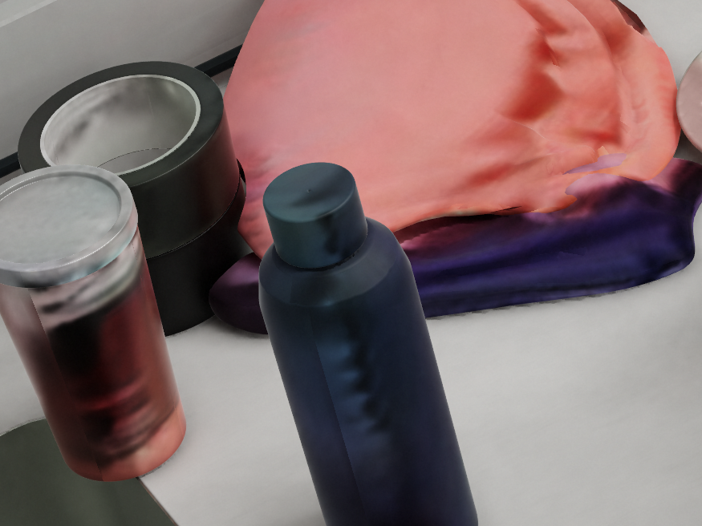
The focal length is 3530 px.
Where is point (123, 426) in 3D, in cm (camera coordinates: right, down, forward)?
(-11.5, 8.3, 178.9)

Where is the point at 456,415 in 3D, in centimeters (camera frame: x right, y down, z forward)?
(5.4, 7.8, 180.1)

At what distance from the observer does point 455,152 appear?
1.909 metres

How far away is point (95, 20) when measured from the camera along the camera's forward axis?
201.3 cm

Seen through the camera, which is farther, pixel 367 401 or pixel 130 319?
pixel 130 319

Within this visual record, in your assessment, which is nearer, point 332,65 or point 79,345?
point 79,345

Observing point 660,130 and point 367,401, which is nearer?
point 367,401

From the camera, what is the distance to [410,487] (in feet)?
5.478

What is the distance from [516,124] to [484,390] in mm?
179

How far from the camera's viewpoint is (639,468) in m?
1.742

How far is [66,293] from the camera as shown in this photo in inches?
67.96

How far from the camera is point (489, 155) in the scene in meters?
1.901

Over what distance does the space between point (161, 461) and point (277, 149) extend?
205 mm

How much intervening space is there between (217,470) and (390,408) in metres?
0.192

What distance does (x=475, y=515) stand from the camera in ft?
5.646

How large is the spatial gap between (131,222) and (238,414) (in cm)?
14.9

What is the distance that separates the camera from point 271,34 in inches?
77.99
